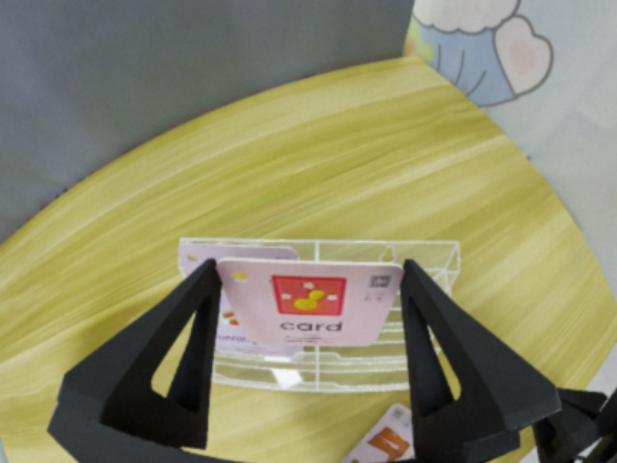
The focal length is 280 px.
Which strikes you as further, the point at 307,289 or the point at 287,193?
the point at 287,193

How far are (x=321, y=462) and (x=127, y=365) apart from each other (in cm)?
22.6

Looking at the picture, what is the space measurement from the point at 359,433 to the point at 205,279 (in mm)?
205

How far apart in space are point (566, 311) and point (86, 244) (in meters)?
0.62

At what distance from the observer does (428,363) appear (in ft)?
0.30

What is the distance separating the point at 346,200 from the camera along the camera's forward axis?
29.8cm

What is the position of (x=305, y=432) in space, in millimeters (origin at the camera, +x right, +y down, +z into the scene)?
(-5, 177, 202)

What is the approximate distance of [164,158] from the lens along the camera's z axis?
0.34 metres

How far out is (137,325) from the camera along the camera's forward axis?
68 millimetres

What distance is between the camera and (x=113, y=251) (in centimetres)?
28.9

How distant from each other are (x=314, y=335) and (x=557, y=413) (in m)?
0.18

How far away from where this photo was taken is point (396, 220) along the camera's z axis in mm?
285

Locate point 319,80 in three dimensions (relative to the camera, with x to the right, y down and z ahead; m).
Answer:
(0.016, -0.239, 0.396)

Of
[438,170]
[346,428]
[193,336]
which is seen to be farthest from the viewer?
[438,170]

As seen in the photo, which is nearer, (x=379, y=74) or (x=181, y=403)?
(x=181, y=403)

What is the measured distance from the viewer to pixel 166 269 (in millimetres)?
276

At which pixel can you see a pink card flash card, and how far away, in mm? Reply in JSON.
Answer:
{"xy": [278, 305], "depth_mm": 129}

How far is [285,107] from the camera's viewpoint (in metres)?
0.37
